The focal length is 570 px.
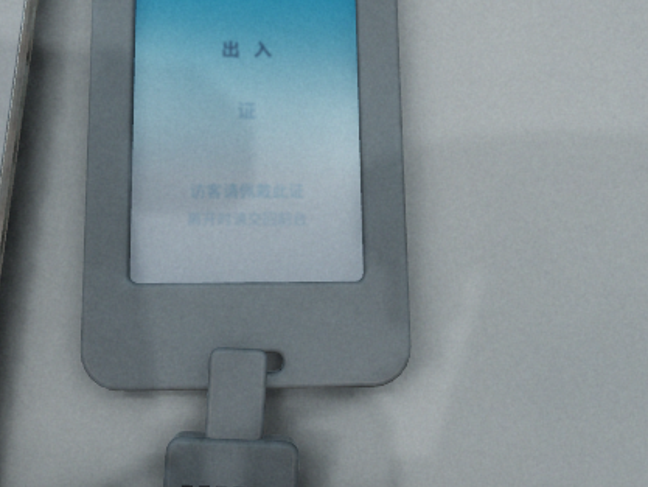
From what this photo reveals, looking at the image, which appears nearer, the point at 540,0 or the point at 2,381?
the point at 2,381

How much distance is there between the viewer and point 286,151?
12.7cm

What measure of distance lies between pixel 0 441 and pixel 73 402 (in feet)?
0.055

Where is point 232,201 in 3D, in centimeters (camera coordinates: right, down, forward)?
(-2.1, -0.9, 12.4)

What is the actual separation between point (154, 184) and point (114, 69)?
0.027 m

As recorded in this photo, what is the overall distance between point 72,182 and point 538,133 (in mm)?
108

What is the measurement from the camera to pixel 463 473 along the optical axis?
12.5 centimetres

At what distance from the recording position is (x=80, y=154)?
0.125 metres

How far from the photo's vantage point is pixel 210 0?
0.130m

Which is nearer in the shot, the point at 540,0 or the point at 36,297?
the point at 36,297

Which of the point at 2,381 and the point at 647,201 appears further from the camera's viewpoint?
the point at 647,201

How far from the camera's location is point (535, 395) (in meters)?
0.129

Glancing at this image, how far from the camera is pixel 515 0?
0.467ft

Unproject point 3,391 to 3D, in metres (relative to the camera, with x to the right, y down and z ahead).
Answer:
(-0.069, 0.032, 0.117)

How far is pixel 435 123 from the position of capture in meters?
0.136

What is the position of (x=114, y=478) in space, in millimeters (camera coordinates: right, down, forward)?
(-45, 50, 117)

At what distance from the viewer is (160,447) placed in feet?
0.390

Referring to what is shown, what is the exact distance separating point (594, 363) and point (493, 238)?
0.116 ft

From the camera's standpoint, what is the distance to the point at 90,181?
0.120 meters

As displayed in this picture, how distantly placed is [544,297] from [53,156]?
116 mm

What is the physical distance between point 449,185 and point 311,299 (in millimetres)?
42
